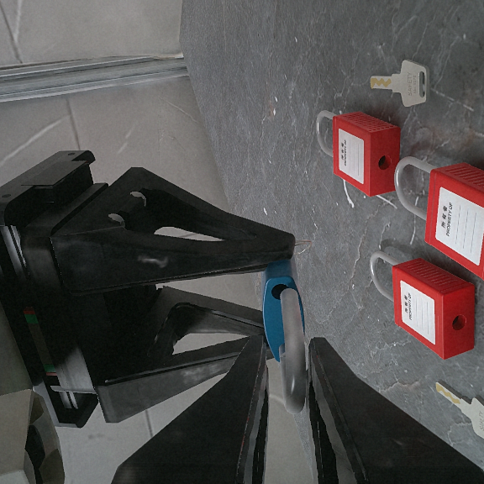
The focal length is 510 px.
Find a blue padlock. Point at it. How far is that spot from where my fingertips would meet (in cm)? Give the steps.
Where the fingertips would meet: pixel (287, 358), depth: about 16.0 cm
Blue padlock: pixel (279, 281), depth: about 17.5 cm
Forward = object depth - fingertip depth = 17.5 - 16.0 = 1.5 cm
Right of the fingertips: about -0.2 cm
Down from the fingertips: about -2.3 cm
Straight-line distance = sqrt(forward^2 + right^2 + down^2) = sqrt(1.5^2 + (-0.2)^2 + (-2.3)^2) = 2.8 cm
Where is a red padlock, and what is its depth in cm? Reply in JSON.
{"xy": [376, 139], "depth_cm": 28.0}
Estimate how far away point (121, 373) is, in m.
0.19
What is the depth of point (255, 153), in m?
0.55
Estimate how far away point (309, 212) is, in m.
0.44
